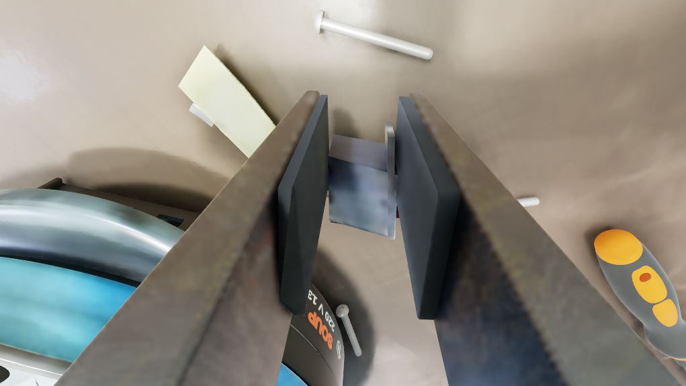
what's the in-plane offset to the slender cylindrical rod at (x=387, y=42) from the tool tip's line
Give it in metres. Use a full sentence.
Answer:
To center the slender cylindrical rod at (x=387, y=42) on the tool axis, the gripper moves 0.008 m to the right and 0.027 m up.
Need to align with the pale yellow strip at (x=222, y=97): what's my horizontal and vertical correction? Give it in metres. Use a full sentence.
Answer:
Lining the jaws up with the pale yellow strip at (x=222, y=97) requires a translation of 0.050 m to the left and 0.009 m up.
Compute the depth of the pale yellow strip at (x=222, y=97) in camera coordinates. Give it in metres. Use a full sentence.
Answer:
From the lens, the pale yellow strip at (x=222, y=97) is about 0.105 m away.
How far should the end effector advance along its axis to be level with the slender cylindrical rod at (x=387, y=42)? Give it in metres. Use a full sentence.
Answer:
Counting only the direction the gripper points, the slender cylindrical rod at (x=387, y=42) is ahead of the jaw tips by 0.018 m.
